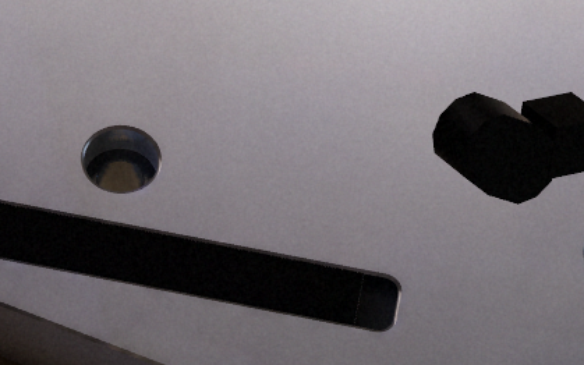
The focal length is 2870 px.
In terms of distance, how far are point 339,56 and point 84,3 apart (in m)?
0.053

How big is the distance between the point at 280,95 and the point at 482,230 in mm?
49

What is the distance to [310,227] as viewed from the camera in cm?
55.5

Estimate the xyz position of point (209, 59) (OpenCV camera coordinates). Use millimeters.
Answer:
(-16, -25, 575)

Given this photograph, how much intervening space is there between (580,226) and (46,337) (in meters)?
0.106

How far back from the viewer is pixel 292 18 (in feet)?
1.907

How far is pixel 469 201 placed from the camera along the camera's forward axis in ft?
1.840

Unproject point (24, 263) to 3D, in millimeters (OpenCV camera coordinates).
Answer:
(-51, 16, 546)

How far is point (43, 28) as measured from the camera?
1.889 ft

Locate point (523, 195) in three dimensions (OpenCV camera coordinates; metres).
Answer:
(0.021, 0.001, 0.268)

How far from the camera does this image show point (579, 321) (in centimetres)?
54.8

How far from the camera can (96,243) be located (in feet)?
1.803

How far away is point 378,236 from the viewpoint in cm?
55.5

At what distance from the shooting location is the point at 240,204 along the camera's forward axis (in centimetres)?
55.7

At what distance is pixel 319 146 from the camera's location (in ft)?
1.854

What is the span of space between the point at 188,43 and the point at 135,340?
0.069 meters

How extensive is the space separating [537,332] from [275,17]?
0.087 meters
